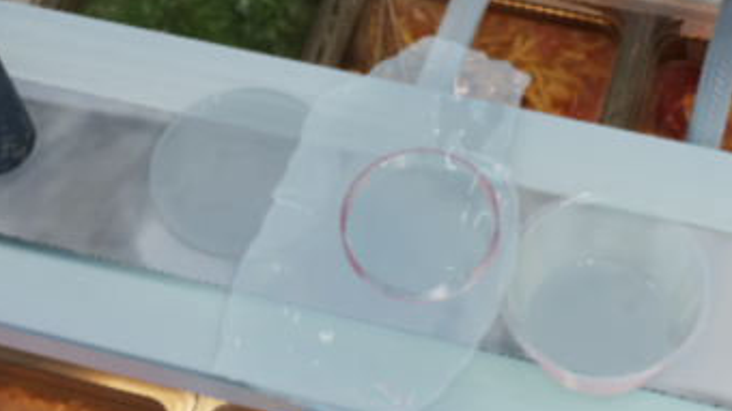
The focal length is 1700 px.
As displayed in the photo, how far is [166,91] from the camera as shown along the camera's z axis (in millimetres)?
1333

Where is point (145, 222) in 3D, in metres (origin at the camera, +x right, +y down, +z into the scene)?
(-0.166, 0.013, 1.283)

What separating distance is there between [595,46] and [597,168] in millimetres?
627

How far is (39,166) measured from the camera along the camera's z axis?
1315mm

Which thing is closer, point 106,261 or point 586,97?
point 106,261

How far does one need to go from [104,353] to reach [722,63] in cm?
53.5

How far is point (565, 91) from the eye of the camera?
1.839 meters

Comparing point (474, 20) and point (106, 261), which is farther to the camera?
point (474, 20)

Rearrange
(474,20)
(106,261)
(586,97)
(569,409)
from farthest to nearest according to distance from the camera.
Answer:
(586,97) → (474,20) → (106,261) → (569,409)

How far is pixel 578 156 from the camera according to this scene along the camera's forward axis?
4.185ft

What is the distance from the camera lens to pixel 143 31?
4.479 ft

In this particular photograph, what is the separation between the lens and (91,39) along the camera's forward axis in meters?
1.365

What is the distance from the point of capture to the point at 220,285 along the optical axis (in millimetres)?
1253

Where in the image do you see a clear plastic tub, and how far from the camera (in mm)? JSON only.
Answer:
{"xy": [623, 274], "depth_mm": 1224}

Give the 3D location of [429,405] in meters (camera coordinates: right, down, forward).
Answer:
(0.045, 0.141, 1.197)

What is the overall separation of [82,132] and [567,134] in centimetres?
37.5

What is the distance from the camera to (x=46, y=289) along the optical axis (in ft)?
4.153

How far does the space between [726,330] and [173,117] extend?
0.452 m
